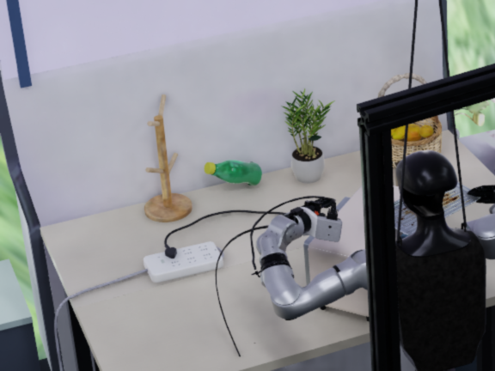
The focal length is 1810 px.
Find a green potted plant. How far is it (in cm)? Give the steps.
Position in the image: (313, 162)
Edges: (297, 179), (310, 93)
Span in the image = √((310 - 297)² + (179 - 93)²) = 87 px
Physical span ≈ 22.4 cm
Distance from the camera = focal length × physical span / span in the image = 1810 × 22.4 / 87 = 466.0 cm
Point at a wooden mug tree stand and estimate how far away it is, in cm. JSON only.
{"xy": [167, 207], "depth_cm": 452.6}
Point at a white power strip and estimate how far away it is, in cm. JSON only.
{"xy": [177, 268], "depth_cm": 426.5}
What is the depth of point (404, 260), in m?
3.771
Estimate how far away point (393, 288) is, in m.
2.950
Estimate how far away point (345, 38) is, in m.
4.561
